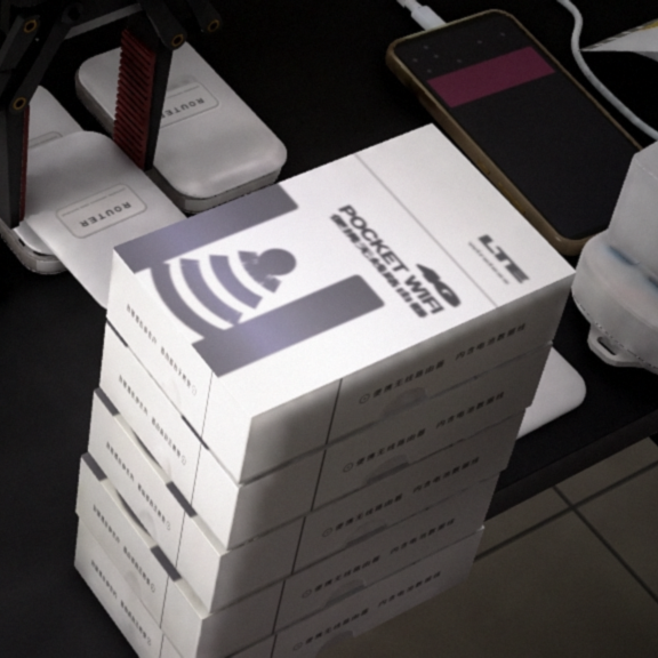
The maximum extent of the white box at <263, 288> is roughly 15 cm.
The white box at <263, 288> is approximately 9 cm in width.
